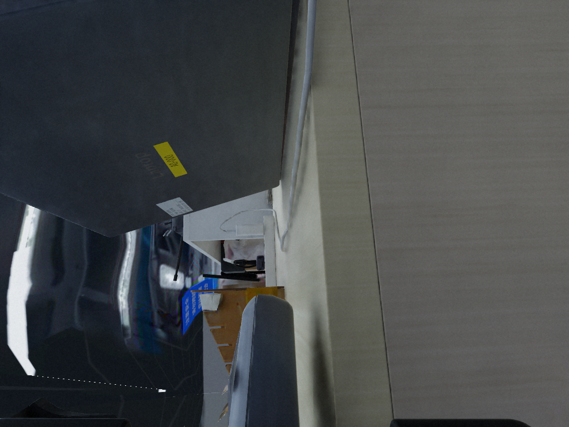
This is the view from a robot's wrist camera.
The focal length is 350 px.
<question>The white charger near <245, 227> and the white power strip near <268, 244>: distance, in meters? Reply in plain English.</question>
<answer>Straight-line distance, the white charger near <245, 227> to the white power strip near <268, 244>: 0.068 m.</answer>
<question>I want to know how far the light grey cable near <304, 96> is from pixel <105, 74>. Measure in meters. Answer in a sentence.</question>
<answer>The distance separating the light grey cable near <304, 96> and pixel <105, 74> is roughly 0.118 m.</answer>
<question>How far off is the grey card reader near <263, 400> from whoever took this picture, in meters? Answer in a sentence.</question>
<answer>In camera coordinates, the grey card reader near <263, 400> has a depth of 0.138 m.</answer>
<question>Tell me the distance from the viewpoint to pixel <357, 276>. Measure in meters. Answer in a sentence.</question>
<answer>The distance from the camera to pixel <357, 276> is 0.163 m.</answer>
